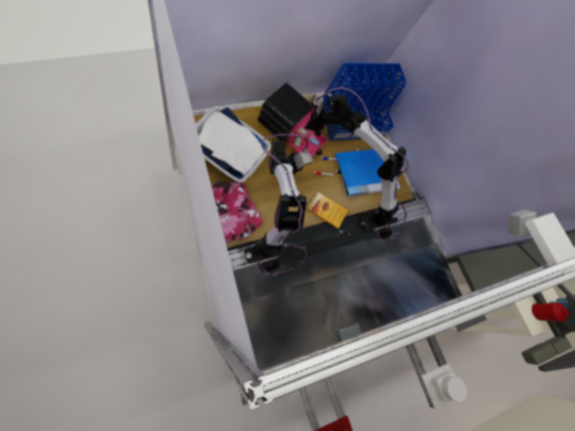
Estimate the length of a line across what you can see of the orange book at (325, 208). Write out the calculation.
True span ≈ 17.1 cm
Edge pixels: (312, 201), (342, 219)
Span in pixels = √((342 − 312)² + (219 − 201)²) = 35 px
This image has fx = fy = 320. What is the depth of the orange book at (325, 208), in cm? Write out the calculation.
Distance from the camera = focal length × true span / span in pixels = 320 × 17.1 / 35 = 156.3 cm
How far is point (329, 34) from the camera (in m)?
1.427
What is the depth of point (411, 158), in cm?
175.3
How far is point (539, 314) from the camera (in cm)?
158.2
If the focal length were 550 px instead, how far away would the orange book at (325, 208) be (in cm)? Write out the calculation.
Distance from the camera = focal length × true span / span in pixels = 550 × 17.1 / 35 = 268.7 cm
